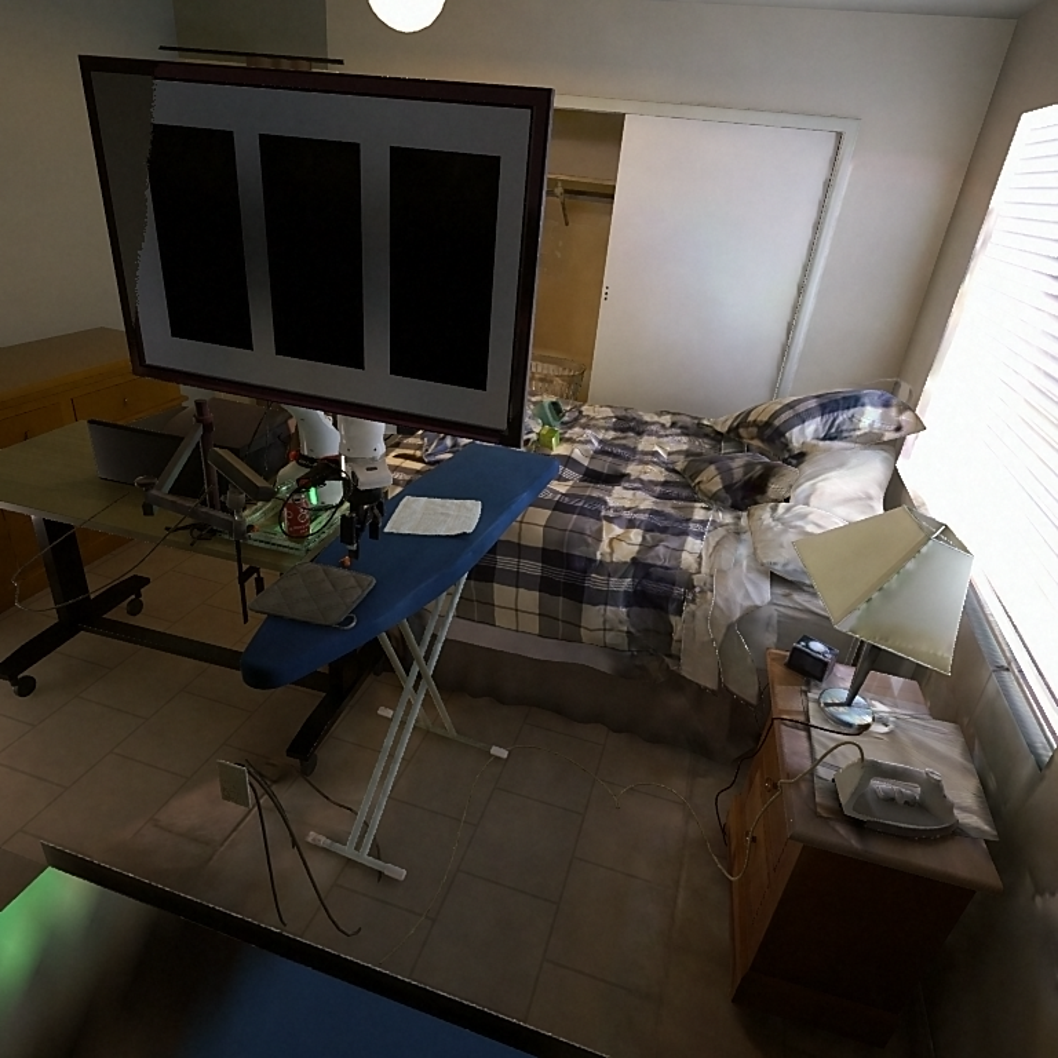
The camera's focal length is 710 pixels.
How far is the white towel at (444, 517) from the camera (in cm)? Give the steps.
Real size ≈ 23.3 cm
Edge pixels: (392, 514), (477, 519)
Size in pixels = √((477 − 392)² + (519 − 514)²) = 85 px
Depth = focal length × real size ÷ size in pixels = 710 × 23.3 ÷ 85 = 194.6 cm
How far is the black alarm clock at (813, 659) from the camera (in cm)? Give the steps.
Real size ≈ 11.9 cm
Edge pixels: (790, 648), (833, 669)
Size in pixels = √((833 − 790)² + (669 − 648)²) = 48 px
Depth = focal length × real size ÷ size in pixels = 710 × 11.9 ÷ 48 = 176.0 cm
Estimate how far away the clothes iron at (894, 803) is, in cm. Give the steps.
Real size ≈ 14.7 cm
Edge pixels: (889, 836), (902, 764)
Size in pixels = √((902 − 889)² + (836 − 764)²) = 73 px
Depth = focal length × real size ÷ size in pixels = 710 × 14.7 ÷ 73 = 143.0 cm
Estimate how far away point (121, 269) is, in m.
1.036
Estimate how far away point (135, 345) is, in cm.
110.9
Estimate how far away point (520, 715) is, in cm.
257.1
